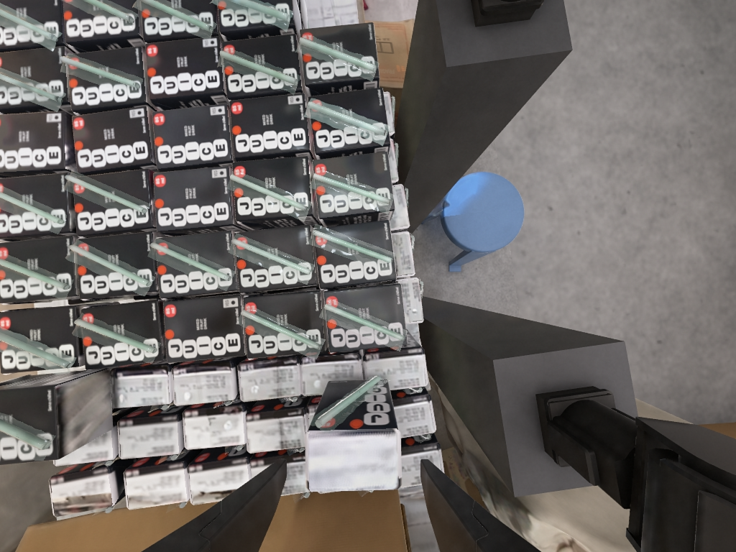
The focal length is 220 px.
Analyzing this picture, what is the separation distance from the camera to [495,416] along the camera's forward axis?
9.71 inches

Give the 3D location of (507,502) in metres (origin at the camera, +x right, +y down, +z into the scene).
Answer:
(0.316, 0.514, 0.512)

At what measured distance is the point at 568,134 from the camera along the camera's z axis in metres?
1.200

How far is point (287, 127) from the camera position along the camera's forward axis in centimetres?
17.7

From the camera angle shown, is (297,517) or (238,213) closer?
(238,213)

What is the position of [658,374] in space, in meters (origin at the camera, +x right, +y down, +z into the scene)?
(1.561, 0.531, 1.208)

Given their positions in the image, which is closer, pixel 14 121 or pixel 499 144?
pixel 14 121

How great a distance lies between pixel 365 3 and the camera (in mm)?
1175

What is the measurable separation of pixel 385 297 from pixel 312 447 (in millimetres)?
100

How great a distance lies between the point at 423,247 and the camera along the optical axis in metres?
1.198

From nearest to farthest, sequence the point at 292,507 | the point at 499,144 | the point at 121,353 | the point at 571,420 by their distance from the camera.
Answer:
the point at 121,353 → the point at 571,420 → the point at 292,507 → the point at 499,144

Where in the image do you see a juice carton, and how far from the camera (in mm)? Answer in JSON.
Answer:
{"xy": [364, 416], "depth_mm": 126}

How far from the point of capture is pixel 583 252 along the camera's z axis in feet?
3.947

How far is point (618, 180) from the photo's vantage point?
1.202 meters

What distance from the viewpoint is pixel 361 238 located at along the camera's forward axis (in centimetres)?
17.4

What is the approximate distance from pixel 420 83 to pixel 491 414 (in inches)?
17.79

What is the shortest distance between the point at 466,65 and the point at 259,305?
328mm

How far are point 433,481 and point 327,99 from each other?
249 mm
